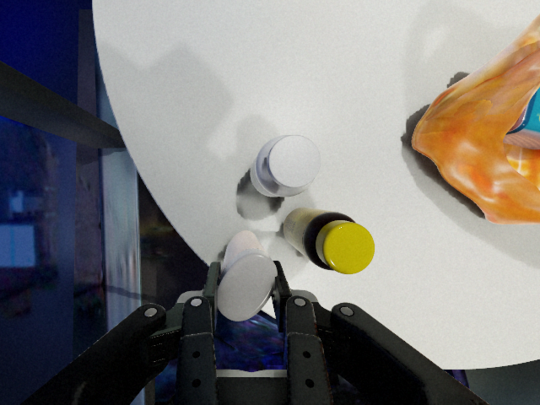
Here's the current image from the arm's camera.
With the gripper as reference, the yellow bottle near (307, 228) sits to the right.
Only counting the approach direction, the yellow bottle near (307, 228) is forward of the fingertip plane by 4.6 cm.
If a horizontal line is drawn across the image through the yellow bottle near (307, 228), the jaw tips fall below it.
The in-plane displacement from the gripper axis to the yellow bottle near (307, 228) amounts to 5.4 cm to the right and 1.5 cm up.
